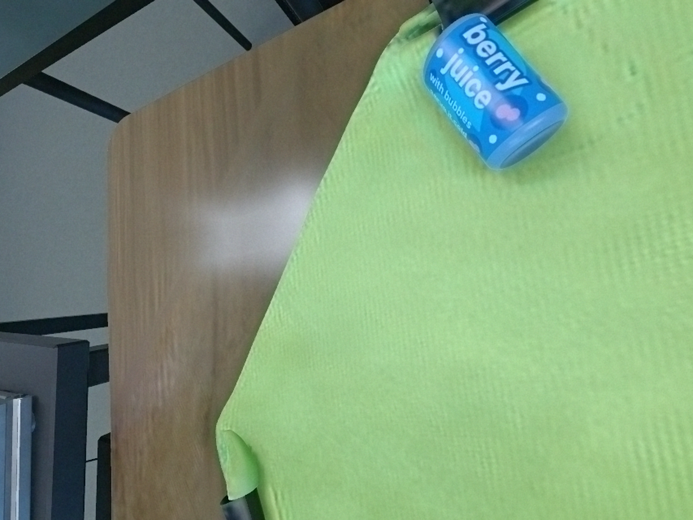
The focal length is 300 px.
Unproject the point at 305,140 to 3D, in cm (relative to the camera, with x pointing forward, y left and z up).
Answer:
(12.4, 1.7, 4.9)

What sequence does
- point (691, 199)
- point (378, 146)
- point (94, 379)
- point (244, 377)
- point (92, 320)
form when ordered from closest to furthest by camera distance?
point (691, 199) → point (378, 146) → point (244, 377) → point (94, 379) → point (92, 320)

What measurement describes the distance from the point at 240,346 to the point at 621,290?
0.434ft

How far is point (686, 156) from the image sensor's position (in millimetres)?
74

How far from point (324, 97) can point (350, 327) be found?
0.296 feet

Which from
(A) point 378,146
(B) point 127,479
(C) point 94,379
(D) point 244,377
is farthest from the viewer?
(C) point 94,379

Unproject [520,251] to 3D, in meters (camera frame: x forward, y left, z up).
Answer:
(0.088, -0.051, 0.003)

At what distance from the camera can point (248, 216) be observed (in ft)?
0.441

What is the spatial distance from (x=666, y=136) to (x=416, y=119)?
0.065 metres

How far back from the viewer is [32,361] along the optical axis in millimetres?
227

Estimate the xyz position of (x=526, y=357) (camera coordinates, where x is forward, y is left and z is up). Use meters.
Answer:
(0.086, -0.051, -0.028)

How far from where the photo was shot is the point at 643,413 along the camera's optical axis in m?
0.075

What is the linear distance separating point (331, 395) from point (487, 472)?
0.174 feet

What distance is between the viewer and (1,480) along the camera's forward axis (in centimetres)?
20.2

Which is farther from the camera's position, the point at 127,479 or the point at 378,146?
the point at 127,479

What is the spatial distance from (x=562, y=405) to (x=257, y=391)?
0.346 ft

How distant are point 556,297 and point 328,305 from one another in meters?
0.072

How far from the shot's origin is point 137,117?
0.567 feet

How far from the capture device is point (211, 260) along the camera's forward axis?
0.142 m

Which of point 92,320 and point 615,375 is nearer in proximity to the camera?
point 615,375

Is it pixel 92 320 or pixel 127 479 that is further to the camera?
pixel 92 320

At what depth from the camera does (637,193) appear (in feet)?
0.254

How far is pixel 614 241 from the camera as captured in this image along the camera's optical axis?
79mm
